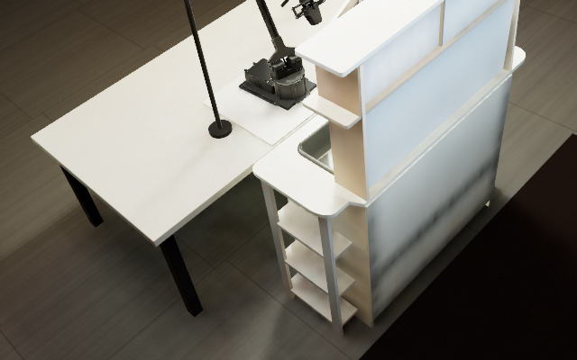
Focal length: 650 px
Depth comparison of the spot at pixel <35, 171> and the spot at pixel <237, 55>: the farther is the spot at pixel <35, 171>.
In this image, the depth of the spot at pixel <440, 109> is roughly 5.3 ft.
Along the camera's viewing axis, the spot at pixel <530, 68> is 8.5 ft out.
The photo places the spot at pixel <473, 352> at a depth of 5.9 ft.
